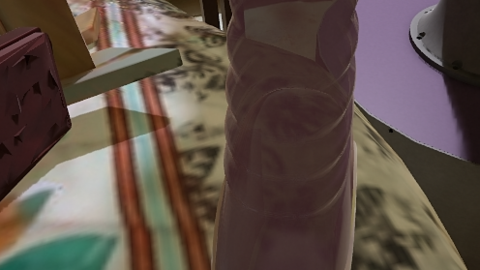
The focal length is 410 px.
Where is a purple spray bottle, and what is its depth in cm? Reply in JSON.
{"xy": [256, 234], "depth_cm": 10.5}
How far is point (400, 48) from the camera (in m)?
0.663
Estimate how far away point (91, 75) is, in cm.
27.9
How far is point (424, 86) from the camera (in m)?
0.590
